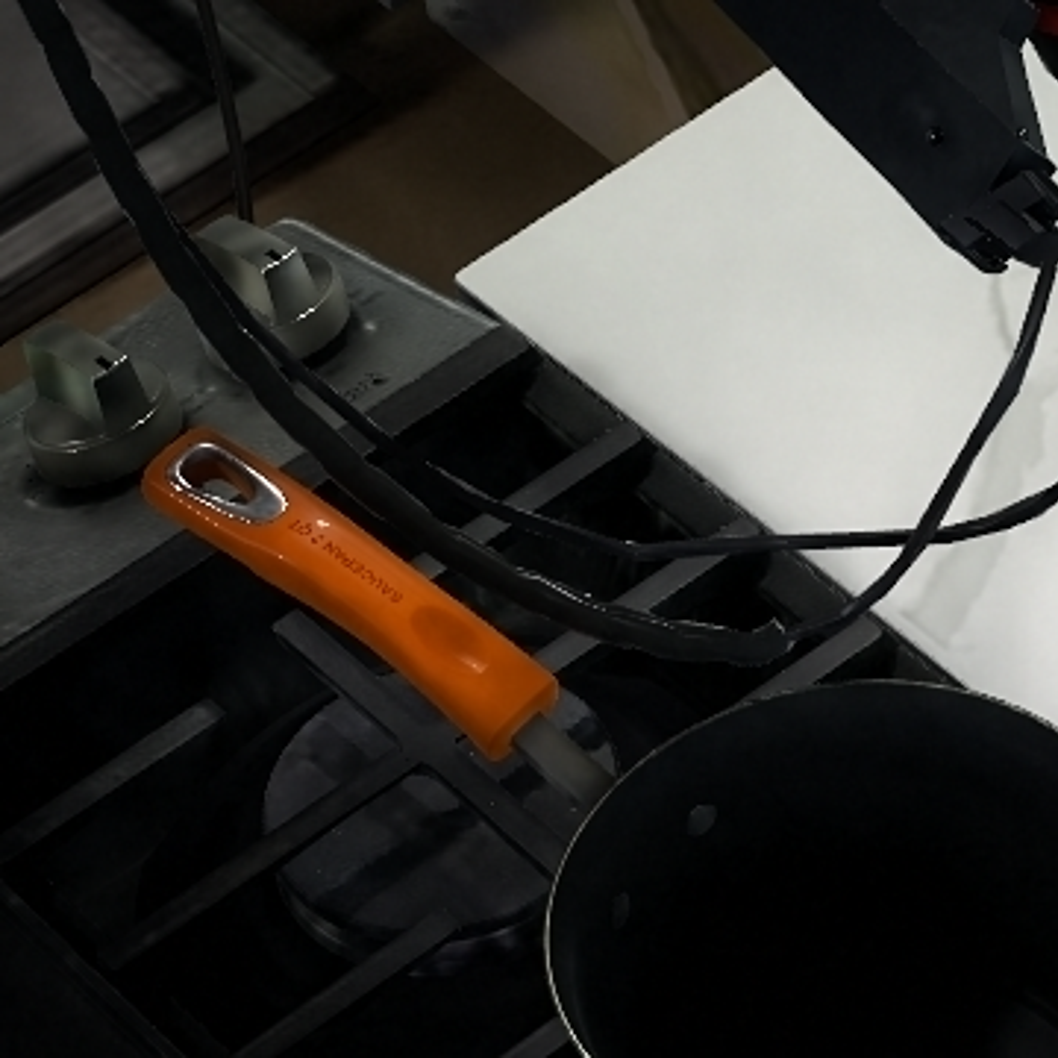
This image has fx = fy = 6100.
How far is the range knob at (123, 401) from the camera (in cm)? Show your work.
Actual size: about 5.0 cm
Opposite edges: (32, 405), (178, 400)
Apparent size = sqrt((178 - 32)^2 + (405 - 400)^2) = 146 px
Depth = focal length * actual size / apparent size = 6100 * 5.0 / 146 = 208.9 cm
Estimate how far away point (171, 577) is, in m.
1.933
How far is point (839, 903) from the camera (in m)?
1.779
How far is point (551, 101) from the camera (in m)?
3.256
